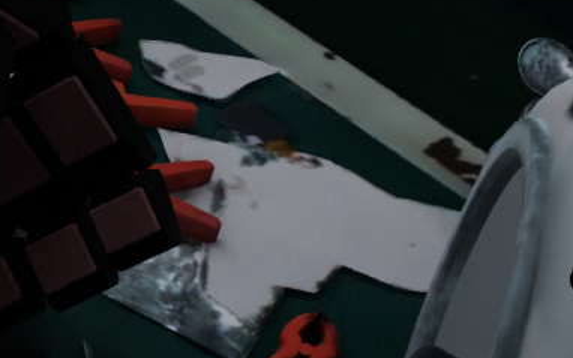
(1) Depth reading at the silver crinkled sheet located at x=182, y=307, in centimetres? Round it. Answer in a sentence.
Solution: The silver crinkled sheet located at x=182, y=307 has a depth from the camera of 54 cm.
(2) Tell me how far into the scene the spot at pixel x=98, y=21 sits, measured from the camera. Answer in centimetres. Round it. Answer in a sentence.
Solution: The photo places the spot at pixel x=98, y=21 at a depth of 68 cm.
(3) As seen in the photo, which lies farther from the camera: the small white paper located at x=179, y=62 or the spot at pixel x=521, y=250? Answer in a sentence.
Solution: Depth comparison of the small white paper located at x=179, y=62 and the spot at pixel x=521, y=250: the farther is the small white paper located at x=179, y=62.
(4) Please report the distance between the lens and the large white sheet located at x=291, y=202. Answer in centimetres. Round it. Answer in a sentence.
Solution: The distance between the lens and the large white sheet located at x=291, y=202 is 61 cm.
